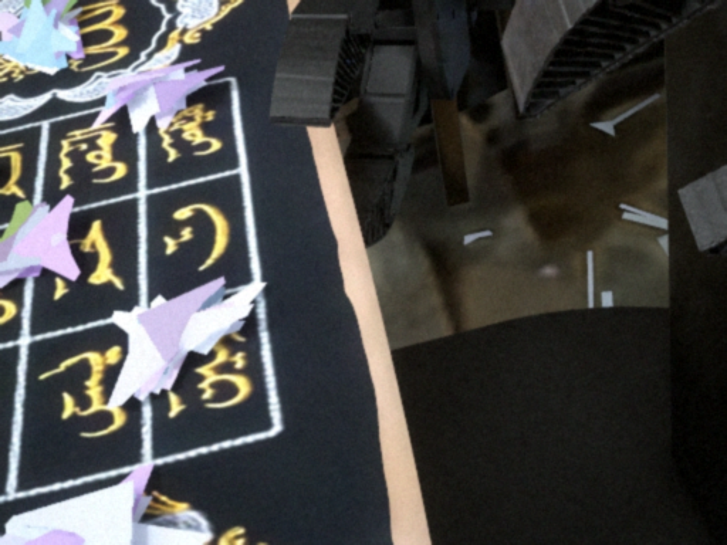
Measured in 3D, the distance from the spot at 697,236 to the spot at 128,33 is 35.3 centimetres.
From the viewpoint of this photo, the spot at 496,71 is 199.7 centimetres away.
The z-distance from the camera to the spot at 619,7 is 29.8 centimetres.
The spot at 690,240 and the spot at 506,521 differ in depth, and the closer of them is the spot at 690,240.
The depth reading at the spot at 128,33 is 64.1 centimetres.
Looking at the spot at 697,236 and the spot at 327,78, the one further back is the spot at 327,78.
